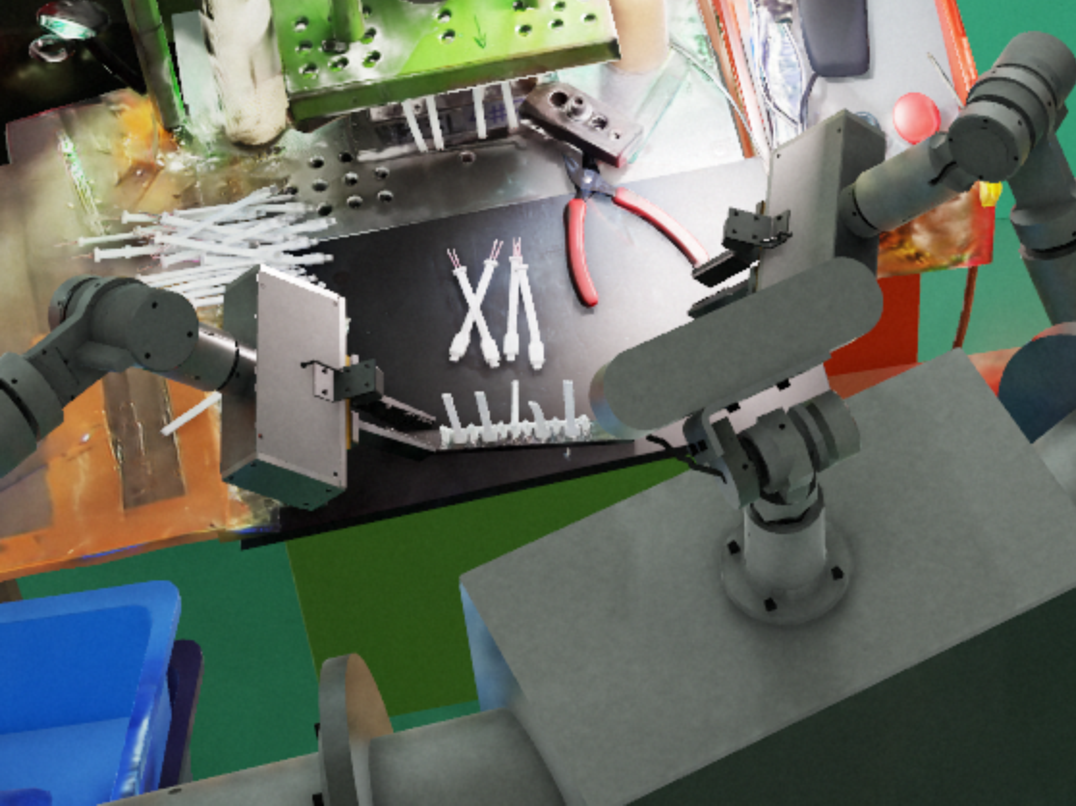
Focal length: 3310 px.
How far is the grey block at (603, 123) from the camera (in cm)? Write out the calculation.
Actual size ≈ 11.0 cm
Opposite edges: (528, 127), (661, 120)
Apparent size = √((661 − 528)² + (127 − 120)²) = 133 px
Distance from the camera = focal length × actual size / apparent size = 3310 × 11.0 / 133 = 273.8 cm
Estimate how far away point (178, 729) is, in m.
2.671
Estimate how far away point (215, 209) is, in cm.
267.8
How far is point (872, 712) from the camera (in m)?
1.798
